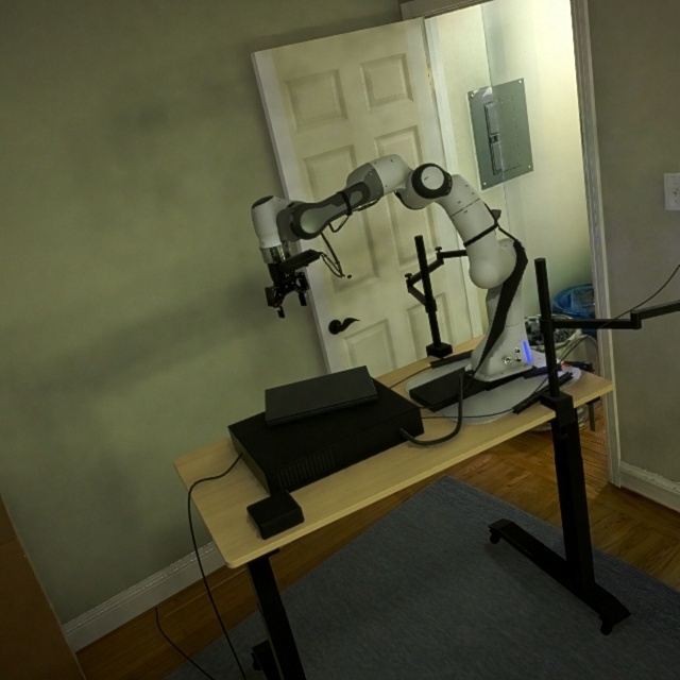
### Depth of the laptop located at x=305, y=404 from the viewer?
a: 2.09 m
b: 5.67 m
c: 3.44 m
a: 2.09 m

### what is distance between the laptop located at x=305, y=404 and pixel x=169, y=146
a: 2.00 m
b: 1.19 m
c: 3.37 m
b: 1.19 m

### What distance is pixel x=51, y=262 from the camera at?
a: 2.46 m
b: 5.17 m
a: 2.46 m

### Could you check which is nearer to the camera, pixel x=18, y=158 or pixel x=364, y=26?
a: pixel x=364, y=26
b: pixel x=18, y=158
b: pixel x=18, y=158

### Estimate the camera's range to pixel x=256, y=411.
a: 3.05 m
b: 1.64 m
a: 3.05 m

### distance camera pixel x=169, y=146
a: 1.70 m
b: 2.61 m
b: 2.61 m

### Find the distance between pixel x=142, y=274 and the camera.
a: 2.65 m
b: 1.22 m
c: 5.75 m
a: 2.65 m

